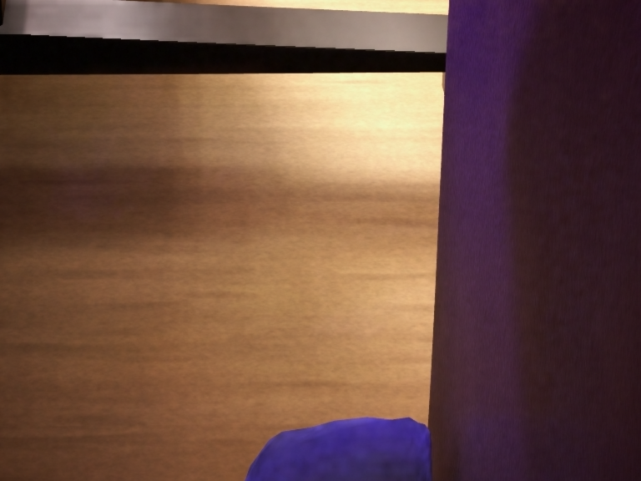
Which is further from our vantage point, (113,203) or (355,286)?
(113,203)

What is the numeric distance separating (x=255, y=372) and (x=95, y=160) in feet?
1.089

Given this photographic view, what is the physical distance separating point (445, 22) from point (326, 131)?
140 millimetres

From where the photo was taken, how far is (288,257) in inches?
57.96

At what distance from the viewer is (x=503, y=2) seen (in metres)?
0.337

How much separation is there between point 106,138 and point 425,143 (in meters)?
0.277

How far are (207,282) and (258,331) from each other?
0.076m

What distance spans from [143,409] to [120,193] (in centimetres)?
29.6

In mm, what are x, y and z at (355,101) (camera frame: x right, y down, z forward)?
(31, -126, 1700)

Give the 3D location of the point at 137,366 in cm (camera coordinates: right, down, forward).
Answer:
(-13.1, 9.0, 134.2)

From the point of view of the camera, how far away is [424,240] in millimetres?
1502

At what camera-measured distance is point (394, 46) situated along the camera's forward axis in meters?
1.580

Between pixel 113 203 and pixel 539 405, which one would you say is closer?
pixel 539 405

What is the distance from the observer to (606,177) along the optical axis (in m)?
0.246

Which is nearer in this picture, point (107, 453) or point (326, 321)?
point (107, 453)

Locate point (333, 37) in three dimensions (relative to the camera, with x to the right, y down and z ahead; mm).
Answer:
(11, -171, 1583)

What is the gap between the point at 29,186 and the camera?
1551mm

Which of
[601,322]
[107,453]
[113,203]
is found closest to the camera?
[601,322]

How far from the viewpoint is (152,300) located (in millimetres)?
1414

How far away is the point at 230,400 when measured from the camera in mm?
1311

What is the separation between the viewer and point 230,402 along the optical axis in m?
1.310

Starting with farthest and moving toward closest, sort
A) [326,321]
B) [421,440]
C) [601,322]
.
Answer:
[326,321], [421,440], [601,322]

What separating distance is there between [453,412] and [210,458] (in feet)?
2.751
